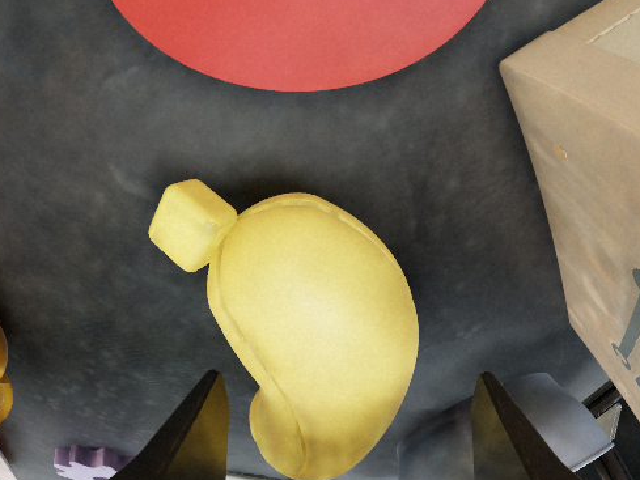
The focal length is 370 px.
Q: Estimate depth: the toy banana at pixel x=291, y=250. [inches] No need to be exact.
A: 2 in
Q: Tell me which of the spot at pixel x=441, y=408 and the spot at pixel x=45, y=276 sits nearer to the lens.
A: The spot at pixel x=45, y=276
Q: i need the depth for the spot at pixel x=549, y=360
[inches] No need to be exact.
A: 6 in
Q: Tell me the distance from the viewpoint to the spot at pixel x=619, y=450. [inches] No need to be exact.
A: 9 in
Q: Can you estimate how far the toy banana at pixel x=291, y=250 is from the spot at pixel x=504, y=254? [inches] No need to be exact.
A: 3 in
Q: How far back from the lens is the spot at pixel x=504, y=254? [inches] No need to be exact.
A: 4 in
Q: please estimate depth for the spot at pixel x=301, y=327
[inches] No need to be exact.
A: 2 in
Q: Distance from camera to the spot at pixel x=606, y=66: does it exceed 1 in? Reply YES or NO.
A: YES
